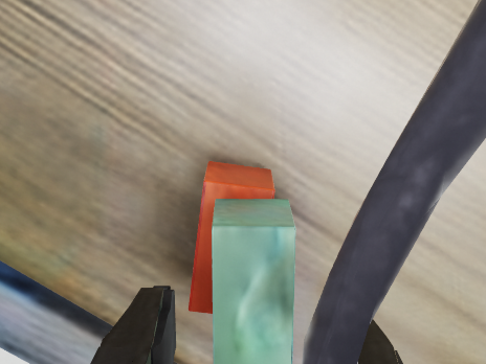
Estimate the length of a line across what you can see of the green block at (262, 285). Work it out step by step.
Actual span: about 3.0 cm
Edges: (212, 285), (294, 285)
Span in pixels = 294 - 212 = 82 px
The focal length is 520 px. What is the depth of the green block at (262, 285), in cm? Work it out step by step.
Distance from the camera = focal length * actual span / span in pixels = 520 * 3.0 / 82 = 19.0 cm
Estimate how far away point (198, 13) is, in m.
0.23
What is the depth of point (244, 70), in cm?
23.4
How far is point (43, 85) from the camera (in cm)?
23.5
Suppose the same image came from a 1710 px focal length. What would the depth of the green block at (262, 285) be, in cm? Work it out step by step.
Distance from the camera = focal length * actual span / span in pixels = 1710 * 3.0 / 82 = 62.6 cm
